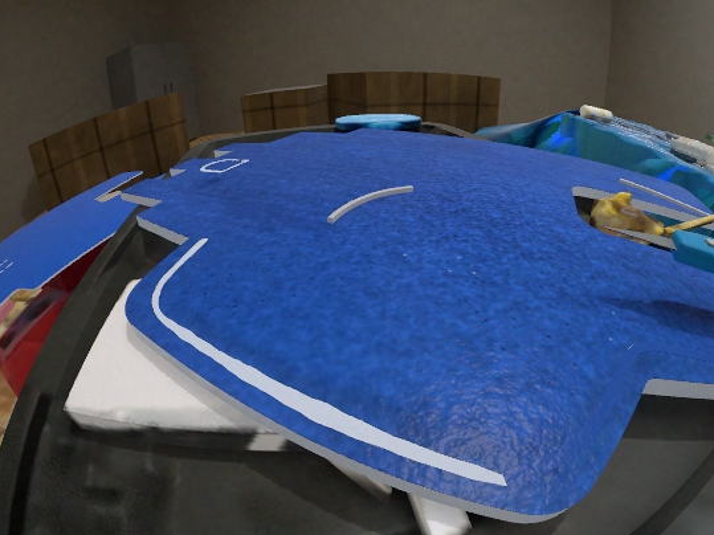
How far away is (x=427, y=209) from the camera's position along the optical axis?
23.1 centimetres

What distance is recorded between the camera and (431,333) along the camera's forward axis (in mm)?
131

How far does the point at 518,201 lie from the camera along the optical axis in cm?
24.1

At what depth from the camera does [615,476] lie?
86 mm

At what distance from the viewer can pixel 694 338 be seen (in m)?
0.10

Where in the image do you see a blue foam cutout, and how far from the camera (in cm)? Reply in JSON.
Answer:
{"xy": [433, 375], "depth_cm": 11.3}

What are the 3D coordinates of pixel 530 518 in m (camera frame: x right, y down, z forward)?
(0.049, 0.074, 0.067)

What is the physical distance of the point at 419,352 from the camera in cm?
12.2

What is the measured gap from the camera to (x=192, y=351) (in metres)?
0.13

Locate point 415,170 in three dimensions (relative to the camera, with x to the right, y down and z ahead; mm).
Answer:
(57, -96, 311)

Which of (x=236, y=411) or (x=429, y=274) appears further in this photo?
(x=429, y=274)

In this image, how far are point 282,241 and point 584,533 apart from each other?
215 millimetres

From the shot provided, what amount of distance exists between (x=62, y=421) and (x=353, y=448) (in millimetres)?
154

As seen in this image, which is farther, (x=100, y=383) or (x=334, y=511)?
(x=100, y=383)

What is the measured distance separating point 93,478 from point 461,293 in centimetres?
20.0

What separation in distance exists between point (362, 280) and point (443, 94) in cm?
187.9

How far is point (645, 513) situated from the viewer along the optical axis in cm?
6.8

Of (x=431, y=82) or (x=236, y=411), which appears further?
(x=431, y=82)
